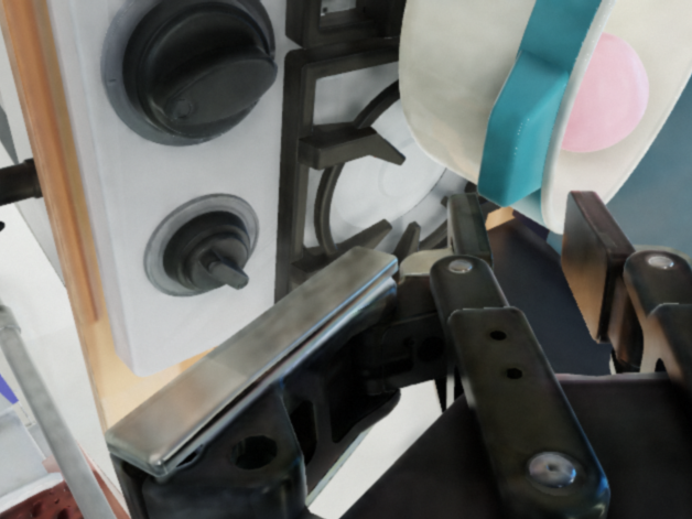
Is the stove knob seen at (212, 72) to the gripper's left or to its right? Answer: Left.
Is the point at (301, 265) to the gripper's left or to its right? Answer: Left.
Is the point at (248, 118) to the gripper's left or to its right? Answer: Left.
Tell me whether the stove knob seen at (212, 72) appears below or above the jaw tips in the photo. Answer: Above.
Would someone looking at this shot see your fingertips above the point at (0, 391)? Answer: Yes.
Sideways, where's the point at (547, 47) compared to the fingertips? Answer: 0.5 cm to the right.
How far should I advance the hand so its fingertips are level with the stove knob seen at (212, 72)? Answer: 4.7 cm.
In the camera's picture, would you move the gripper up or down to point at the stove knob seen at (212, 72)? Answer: Up.
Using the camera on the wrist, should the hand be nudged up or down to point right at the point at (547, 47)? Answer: Up.
